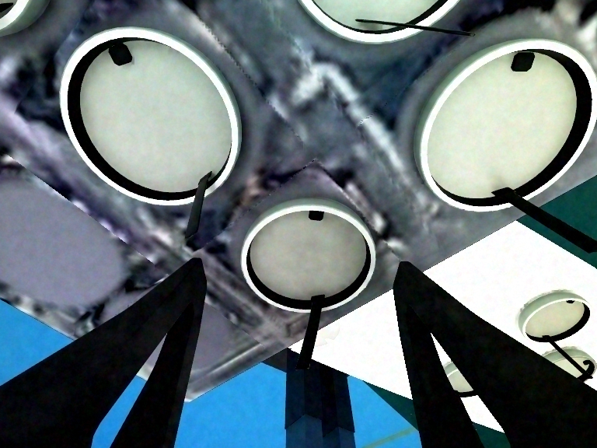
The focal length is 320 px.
(1) Depth of pixel x=428, y=339 from the viewer? Tell me briefly.
Solution: 9.7 centimetres, roughly.
(2) Depth of pixel x=54, y=199 from the viewer? Tell me briefly.
Solution: 10.8 centimetres, roughly.
(3) Depth of pixel x=396, y=288 from the viewer? Tell me briefly.
Solution: 11.2 centimetres, roughly.
(4) Depth of pixel x=140, y=47 from the viewer? Tell me briefly.
Solution: 8.1 centimetres, roughly.
(5) Depth of pixel x=518, y=18 from the viewer? Tell me briefly.
Solution: 8.2 centimetres, roughly.
(6) Depth of pixel x=487, y=102 from the viewer? Tell me briefly.
Solution: 8.8 centimetres, roughly.
(7) Camera distance of pixel x=458, y=242? Tell me briefly.
Solution: The depth is 11.5 centimetres.
